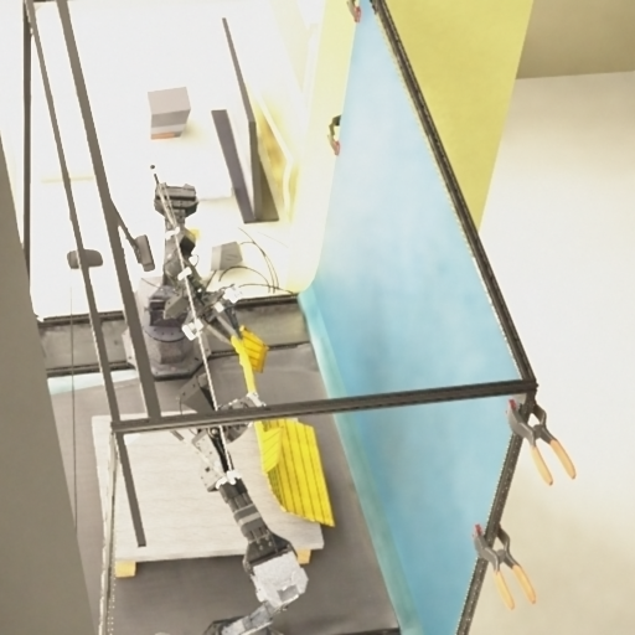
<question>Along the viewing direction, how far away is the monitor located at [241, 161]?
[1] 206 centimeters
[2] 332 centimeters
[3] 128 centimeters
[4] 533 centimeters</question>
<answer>[4]</answer>
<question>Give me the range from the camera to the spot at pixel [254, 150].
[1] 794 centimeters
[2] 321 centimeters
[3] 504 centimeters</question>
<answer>[3]</answer>
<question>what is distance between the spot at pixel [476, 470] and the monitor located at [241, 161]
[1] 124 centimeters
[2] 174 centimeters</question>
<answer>[2]</answer>
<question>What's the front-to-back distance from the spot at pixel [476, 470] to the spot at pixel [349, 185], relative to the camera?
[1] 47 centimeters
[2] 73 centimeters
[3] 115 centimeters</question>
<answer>[2]</answer>
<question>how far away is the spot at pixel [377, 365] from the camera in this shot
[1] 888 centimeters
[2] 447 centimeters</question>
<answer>[2]</answer>
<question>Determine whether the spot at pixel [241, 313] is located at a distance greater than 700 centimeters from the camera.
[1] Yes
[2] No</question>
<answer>[2]</answer>
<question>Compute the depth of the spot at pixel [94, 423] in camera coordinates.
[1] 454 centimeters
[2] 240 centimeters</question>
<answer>[1]</answer>
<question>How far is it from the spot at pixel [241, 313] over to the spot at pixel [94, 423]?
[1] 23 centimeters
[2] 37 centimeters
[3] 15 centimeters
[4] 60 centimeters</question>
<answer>[4]</answer>
